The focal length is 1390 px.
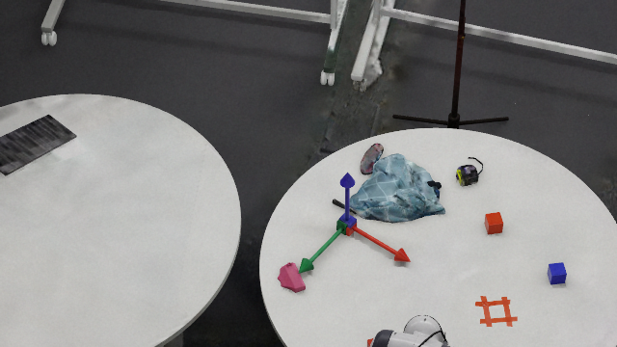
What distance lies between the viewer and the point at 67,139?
4825 millimetres

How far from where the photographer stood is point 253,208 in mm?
5579

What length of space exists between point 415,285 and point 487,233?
0.32 meters

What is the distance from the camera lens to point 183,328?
4319 mm

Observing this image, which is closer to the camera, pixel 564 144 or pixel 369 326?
pixel 369 326

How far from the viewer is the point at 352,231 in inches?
179.06

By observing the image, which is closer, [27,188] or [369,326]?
[369,326]

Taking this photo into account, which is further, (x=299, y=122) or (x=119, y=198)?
(x=299, y=122)

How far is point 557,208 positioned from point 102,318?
1538mm

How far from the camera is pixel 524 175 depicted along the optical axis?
15.462 feet

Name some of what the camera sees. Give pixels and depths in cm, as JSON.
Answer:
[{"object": "light blue cloth", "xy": [399, 197], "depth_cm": 459.5}, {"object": "blue block", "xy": [555, 278], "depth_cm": 438.3}, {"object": "red-orange block", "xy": [496, 226], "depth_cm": 452.0}]

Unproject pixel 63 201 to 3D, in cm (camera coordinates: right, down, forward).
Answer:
(-82.4, 9.6, 465.5)

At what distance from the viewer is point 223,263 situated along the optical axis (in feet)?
14.67

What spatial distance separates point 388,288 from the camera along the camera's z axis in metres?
4.41

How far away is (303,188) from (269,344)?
2.483ft

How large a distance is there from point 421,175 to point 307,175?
0.39 m

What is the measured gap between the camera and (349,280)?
442.8 centimetres

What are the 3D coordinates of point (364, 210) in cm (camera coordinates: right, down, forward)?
(18.6, 12.3, 457.4)
